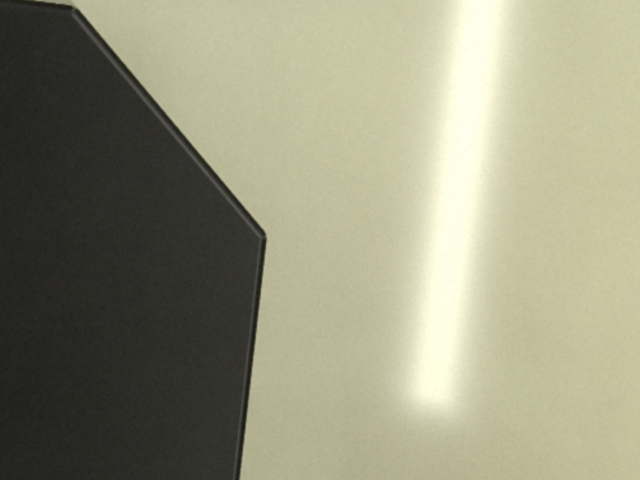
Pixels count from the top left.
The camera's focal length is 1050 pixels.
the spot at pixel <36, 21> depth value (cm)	29.5
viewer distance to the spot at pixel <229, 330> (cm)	32.9
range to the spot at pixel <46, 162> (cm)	30.4
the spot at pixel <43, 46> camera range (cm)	29.7
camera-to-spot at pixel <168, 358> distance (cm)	32.7
